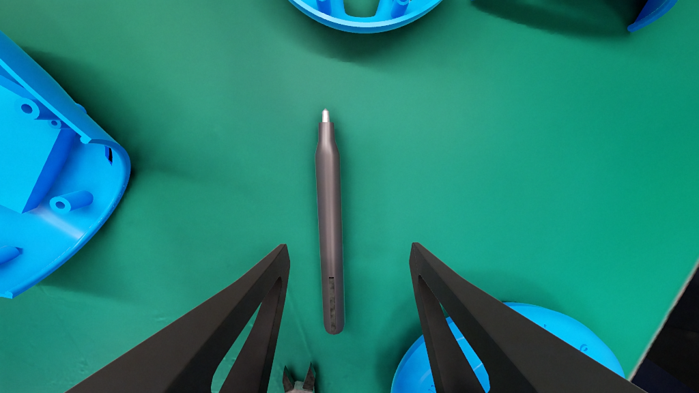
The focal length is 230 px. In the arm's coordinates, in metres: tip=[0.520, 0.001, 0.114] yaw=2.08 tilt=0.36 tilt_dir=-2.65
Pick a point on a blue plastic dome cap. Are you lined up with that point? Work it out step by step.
Blue plastic dome cap: at (649, 9)
Spot straight below the gripper: (349, 226)
Offset right in the image ≈ 0.162 m
Offset up in the image ≈ 0.120 m
Image right, in the arm's axes = (cos(yaw), sin(yaw)) = (cos(2.08), sin(2.08)) = (-0.487, 0.873)
Image up, in the arm's axes = (-sin(yaw), cos(yaw)) = (-0.873, -0.487)
Move = offset right * image right + offset up * image up = 0.162 * (-0.487, 0.873) + 0.120 * (-0.873, -0.487) = (-0.184, 0.083) m
Goal = tip + move = (0.520, 0.001) + (-0.184, 0.083) = (0.336, 0.084) m
Length of the move = sqrt((-0.184)^2 + 0.083^2) = 0.202 m
Lined up (within 0.02 m)? 0.202 >= 0.02, so no
